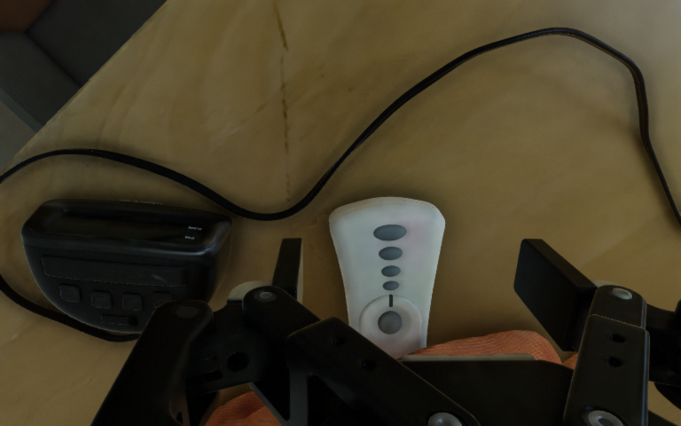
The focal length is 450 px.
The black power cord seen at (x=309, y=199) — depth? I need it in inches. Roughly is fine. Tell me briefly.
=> 10 in or so.
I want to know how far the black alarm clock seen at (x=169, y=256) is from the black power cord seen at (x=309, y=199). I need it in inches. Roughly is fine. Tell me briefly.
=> That's roughly 3 in.
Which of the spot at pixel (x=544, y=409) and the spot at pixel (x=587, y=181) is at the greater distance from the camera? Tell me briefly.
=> My answer is the spot at pixel (x=587, y=181).
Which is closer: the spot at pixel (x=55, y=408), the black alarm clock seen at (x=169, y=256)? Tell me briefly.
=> It's the black alarm clock seen at (x=169, y=256).
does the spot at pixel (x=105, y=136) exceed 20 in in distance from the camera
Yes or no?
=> no
